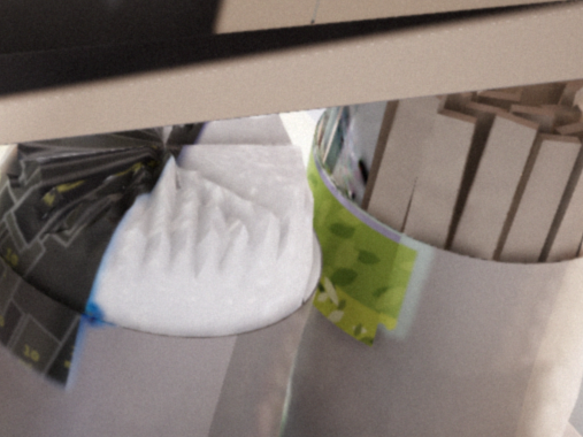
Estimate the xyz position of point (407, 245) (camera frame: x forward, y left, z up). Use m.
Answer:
(1.351, -0.055, -0.013)

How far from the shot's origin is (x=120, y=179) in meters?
1.277

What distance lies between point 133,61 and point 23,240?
22.0 centimetres

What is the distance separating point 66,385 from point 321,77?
0.768 ft

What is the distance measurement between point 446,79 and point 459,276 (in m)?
0.207

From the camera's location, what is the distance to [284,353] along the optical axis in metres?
1.316

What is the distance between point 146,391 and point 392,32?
23.4 cm

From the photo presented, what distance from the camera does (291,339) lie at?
131.5 cm

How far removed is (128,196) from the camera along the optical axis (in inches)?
50.02

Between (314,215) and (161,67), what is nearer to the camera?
(161,67)

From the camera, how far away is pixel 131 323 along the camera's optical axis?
1262mm

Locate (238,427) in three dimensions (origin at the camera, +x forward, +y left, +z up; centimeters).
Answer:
(131.9, 2.4, -9.6)

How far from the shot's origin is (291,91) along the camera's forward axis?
1.123m

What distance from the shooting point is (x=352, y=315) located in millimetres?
1385

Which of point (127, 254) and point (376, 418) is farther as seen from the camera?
point (376, 418)

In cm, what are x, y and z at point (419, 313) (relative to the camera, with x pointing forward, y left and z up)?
(136.8, -6.1, -4.5)

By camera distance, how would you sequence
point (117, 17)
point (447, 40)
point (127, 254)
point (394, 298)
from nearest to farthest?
point (117, 17), point (447, 40), point (127, 254), point (394, 298)

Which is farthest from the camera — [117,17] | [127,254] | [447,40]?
[127,254]

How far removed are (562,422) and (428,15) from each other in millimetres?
370

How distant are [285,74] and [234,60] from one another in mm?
27

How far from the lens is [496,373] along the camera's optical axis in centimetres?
139.0

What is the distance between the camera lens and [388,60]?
1141 millimetres
